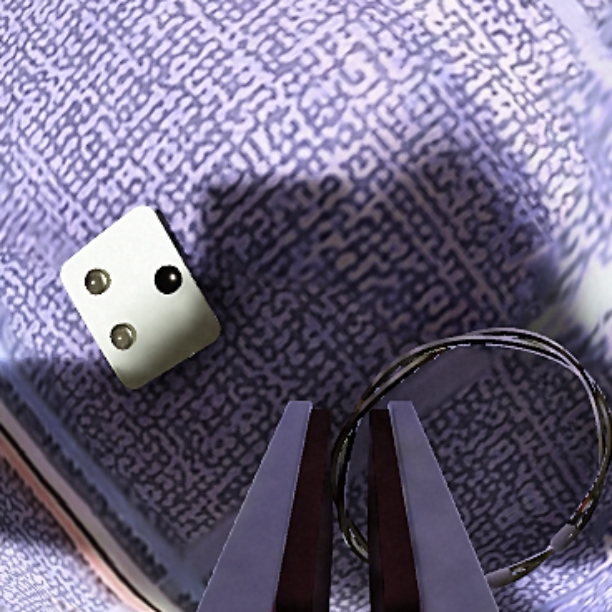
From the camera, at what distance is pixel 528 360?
9.8cm

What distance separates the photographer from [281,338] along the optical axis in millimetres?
103

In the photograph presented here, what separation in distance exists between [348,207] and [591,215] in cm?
4.8

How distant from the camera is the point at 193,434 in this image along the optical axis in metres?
0.11

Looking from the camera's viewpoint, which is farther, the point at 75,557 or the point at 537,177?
the point at 75,557

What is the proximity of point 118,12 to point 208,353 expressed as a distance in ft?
0.25

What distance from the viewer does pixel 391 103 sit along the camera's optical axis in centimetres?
9.2

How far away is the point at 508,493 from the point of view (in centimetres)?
10.4

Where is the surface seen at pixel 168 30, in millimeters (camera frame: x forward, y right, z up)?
(93, -28, 56)

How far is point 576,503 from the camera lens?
0.10m

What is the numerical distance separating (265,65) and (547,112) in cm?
5.5

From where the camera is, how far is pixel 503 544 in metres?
0.10

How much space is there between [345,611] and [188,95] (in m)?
0.12

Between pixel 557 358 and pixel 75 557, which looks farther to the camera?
pixel 75 557

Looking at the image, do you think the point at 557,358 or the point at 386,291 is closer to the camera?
the point at 557,358

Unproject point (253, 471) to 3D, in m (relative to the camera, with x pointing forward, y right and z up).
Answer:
(0.108, -0.012, -0.036)

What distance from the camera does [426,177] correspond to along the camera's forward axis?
0.309 feet
